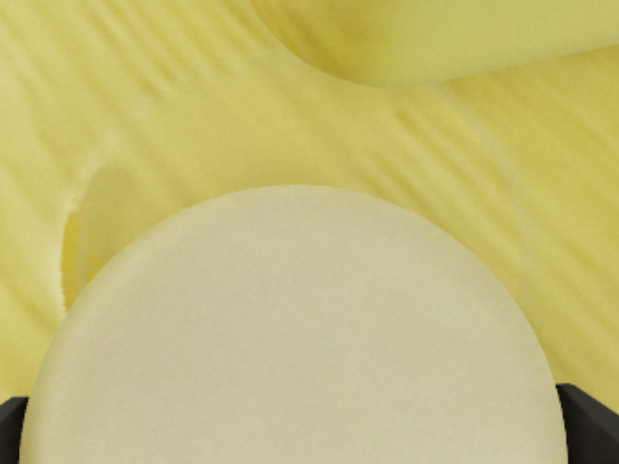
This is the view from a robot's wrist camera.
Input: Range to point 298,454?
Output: Roughly 10.0 centimetres.
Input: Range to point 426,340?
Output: Roughly 10.5 centimetres.
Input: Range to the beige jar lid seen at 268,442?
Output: Roughly 10.0 centimetres.
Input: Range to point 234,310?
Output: Roughly 10.6 centimetres.
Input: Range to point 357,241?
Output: Roughly 11.0 centimetres.
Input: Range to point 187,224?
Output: Roughly 11.1 centimetres.
